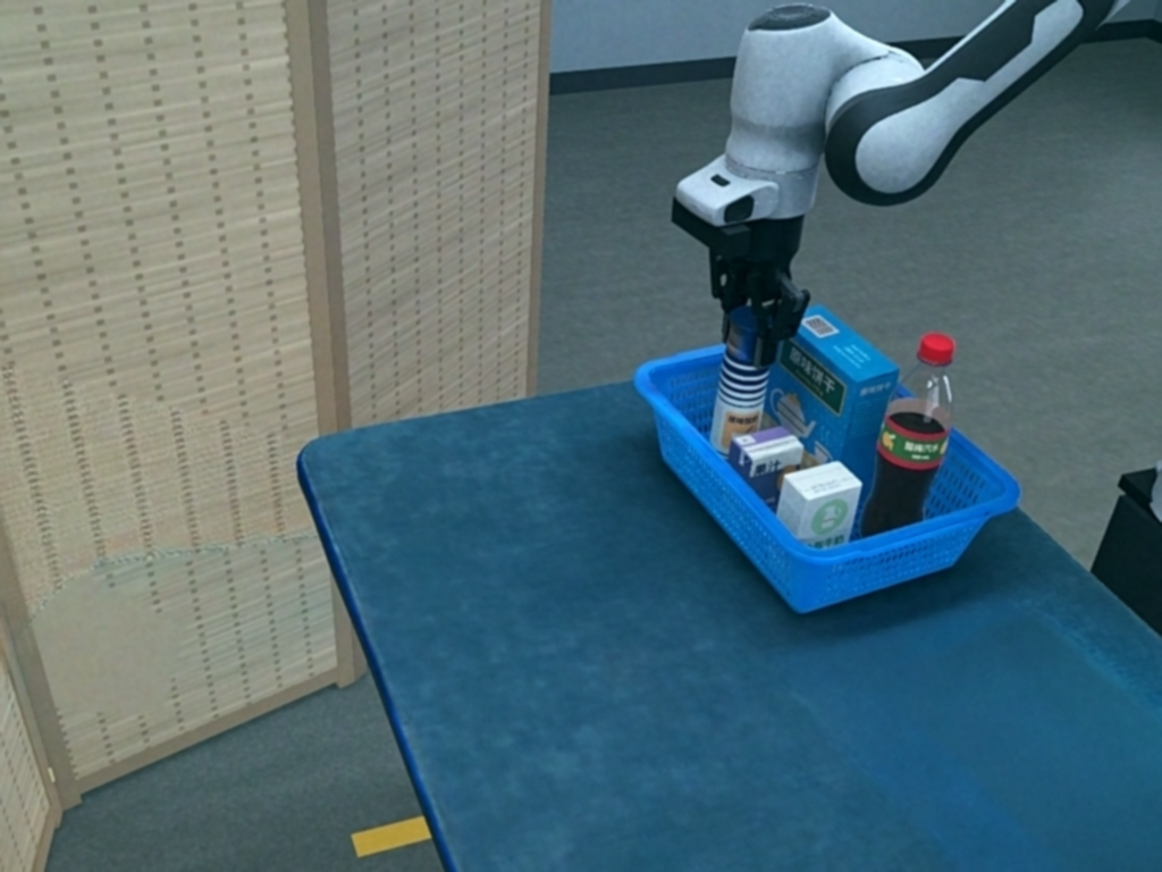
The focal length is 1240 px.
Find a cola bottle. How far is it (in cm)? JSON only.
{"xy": [909, 420], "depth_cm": 116.1}
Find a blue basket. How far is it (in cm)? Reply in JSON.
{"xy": [999, 497], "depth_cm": 118.4}
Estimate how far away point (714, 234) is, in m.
1.138
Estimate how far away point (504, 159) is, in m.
1.992
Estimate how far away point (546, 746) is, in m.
1.041
